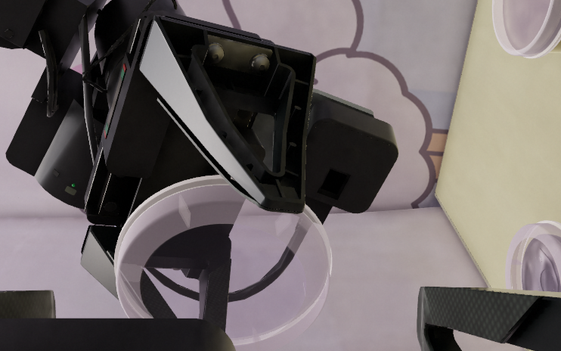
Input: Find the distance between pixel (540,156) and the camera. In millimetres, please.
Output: About 461 millimeters.
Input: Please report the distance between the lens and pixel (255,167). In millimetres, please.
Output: About 172 millimeters.
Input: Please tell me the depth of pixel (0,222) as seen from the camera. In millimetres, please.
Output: Approximately 596 millimeters.
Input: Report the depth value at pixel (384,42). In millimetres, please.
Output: Around 576 millimeters.
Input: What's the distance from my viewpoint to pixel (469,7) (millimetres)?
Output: Its depth is about 573 millimeters.
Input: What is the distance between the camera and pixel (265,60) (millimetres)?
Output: It's about 209 millimeters away.
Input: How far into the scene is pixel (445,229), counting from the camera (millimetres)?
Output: Depth: 631 millimeters.
